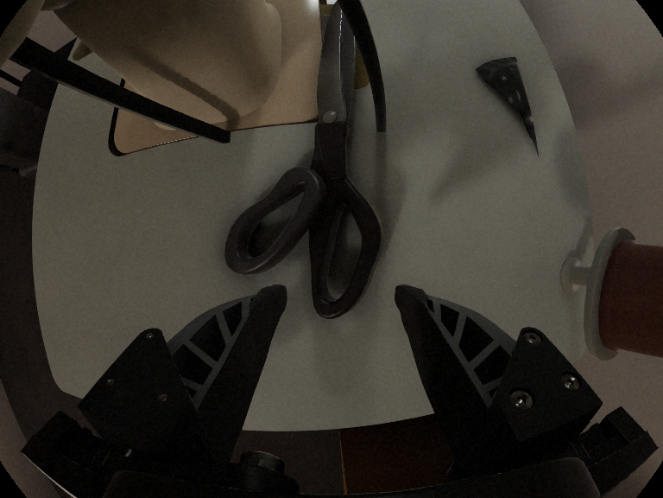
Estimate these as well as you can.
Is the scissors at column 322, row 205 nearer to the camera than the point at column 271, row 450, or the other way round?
The scissors at column 322, row 205

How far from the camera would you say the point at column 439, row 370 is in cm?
6.8 cm

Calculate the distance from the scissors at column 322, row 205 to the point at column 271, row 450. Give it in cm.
117.2 cm

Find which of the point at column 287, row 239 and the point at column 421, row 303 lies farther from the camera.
The point at column 287, row 239

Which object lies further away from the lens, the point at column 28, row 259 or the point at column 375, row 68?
The point at column 28, row 259

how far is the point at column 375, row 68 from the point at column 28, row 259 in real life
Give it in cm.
188.4 cm

